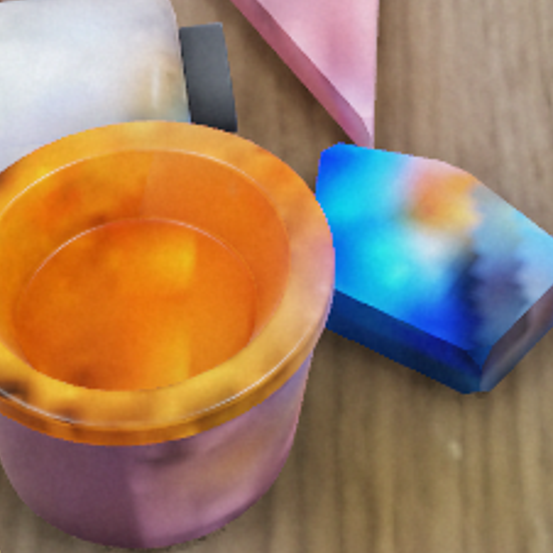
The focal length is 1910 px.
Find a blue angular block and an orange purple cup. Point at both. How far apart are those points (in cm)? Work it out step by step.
Blue angular block: at (431, 299), depth ≈ 33.0 cm
Orange purple cup: at (184, 363), depth ≈ 30.6 cm
Difference in the image plane ≈ 4.5 cm
Depth difference = 33.0 - 30.6 = 2.4 cm
Total distance = sqrt(difference in the image plane^2 + depth difference^2) = sqrt(4.5^2 + 2.4^2) = 5.1 cm
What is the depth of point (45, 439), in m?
0.296
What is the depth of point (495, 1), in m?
0.398
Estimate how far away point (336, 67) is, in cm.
37.6
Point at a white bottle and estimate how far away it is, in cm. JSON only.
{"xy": [33, 84], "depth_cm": 35.4}
